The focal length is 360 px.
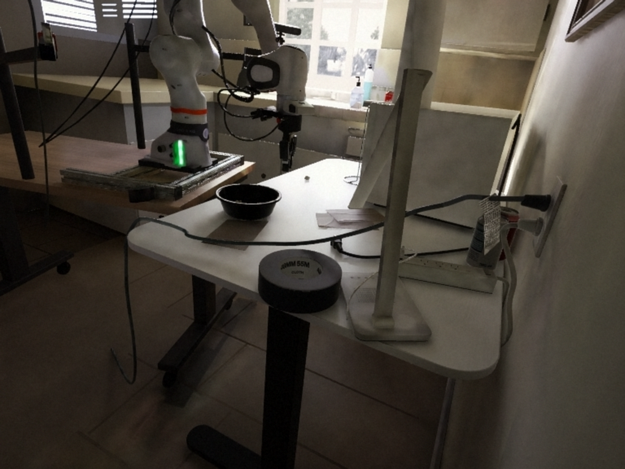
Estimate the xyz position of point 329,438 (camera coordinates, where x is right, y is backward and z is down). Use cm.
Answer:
(5.9, -122.0, 69.3)

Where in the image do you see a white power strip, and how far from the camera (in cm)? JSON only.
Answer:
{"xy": [424, 268], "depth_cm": 73.2}

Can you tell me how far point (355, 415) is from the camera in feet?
4.303

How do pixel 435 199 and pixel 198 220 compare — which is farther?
pixel 435 199

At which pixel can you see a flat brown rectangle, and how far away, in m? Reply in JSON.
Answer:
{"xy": [367, 212], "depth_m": 1.085}

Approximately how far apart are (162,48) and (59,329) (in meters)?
1.300

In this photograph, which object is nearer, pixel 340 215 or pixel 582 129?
pixel 582 129

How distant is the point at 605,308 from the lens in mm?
270

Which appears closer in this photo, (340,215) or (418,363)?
(418,363)

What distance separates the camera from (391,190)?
1.740ft

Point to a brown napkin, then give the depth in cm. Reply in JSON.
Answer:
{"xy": [325, 221], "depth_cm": 99.5}

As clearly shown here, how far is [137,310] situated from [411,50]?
5.277 ft

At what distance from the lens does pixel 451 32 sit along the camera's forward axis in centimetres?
190.9

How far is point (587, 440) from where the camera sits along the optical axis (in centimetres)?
24.0

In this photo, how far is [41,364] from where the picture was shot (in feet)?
4.574

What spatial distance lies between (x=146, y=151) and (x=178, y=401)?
1020 mm

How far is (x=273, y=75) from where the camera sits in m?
1.018

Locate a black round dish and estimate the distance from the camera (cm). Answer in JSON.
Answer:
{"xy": [250, 197], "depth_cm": 106.9}

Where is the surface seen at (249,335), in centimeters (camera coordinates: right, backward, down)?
(-29.1, -165.6, 46.4)

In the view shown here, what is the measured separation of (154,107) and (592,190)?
224.1 centimetres

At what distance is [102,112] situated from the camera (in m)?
2.046

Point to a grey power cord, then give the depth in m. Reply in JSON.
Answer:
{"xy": [125, 252], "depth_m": 0.892}

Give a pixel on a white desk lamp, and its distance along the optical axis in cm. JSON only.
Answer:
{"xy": [378, 304], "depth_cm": 56.9}
